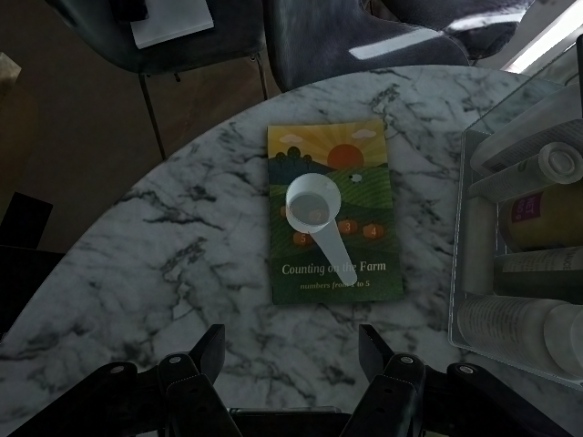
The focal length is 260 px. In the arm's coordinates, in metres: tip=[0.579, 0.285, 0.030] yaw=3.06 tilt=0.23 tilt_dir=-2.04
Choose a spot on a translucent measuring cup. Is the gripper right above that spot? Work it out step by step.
Translucent measuring cup: at (321, 194)
Going straight down, the gripper lands at: (282, 312)
Offset right in the image ≈ 0.038 m
Offset up in the image ≈ 0.115 m
Image right, in the arm's axes = (cos(yaw), sin(yaw)) = (cos(3.06), sin(3.06)) = (-0.997, 0.082)
Image up, in the arm's axes = (-sin(yaw), cos(yaw)) = (-0.082, -0.997)
Move = offset right × image right + offset up × image up = 0.038 × (-0.997, 0.082) + 0.115 × (-0.082, -0.997) = (-0.047, -0.112) m
New position = tip + move = (0.579, 0.285) + (-0.047, -0.112) = (0.532, 0.173) m
Distance to move = √((-0.047)² + (-0.112)²) = 0.121 m
Lined up (within 0.02 m)? 0.121 ≥ 0.02, so no
